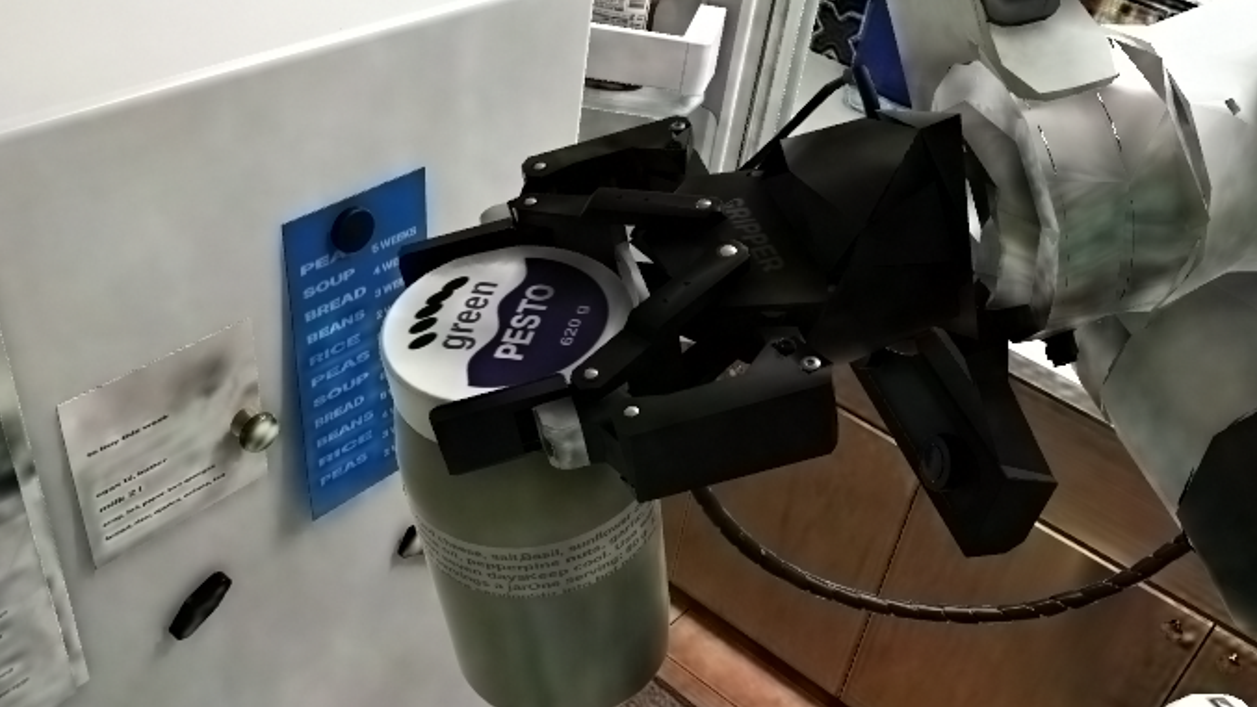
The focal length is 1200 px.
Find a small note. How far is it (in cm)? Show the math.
Location: (160, 474)
Edges: (74, 488), (259, 402)
Size in pixels = sqrt((259 - 74)**2 + (488 - 402)**2) = 204 px
True size ~ 8.6 cm
Distance from the camera = focal length * true size / size in pixels = 1200 * 8.6 / 204 = 50.6 cm
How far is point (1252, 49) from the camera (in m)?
0.347
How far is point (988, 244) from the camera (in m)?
0.358
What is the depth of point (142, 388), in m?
0.485
